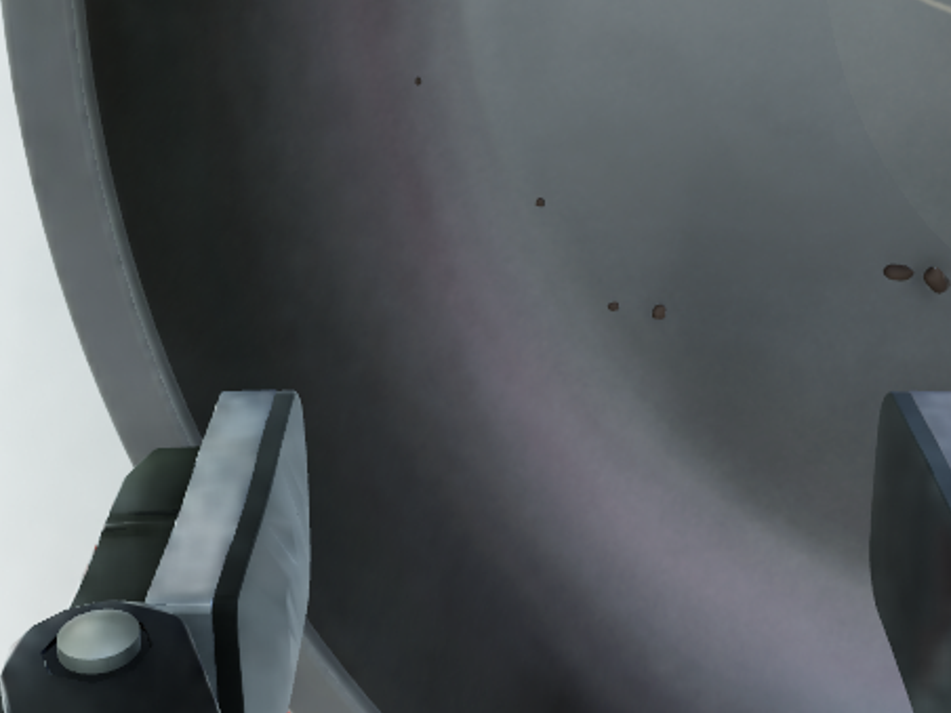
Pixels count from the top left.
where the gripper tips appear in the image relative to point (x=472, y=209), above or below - below
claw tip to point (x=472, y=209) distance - 74 mm
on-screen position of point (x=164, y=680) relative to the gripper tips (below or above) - below
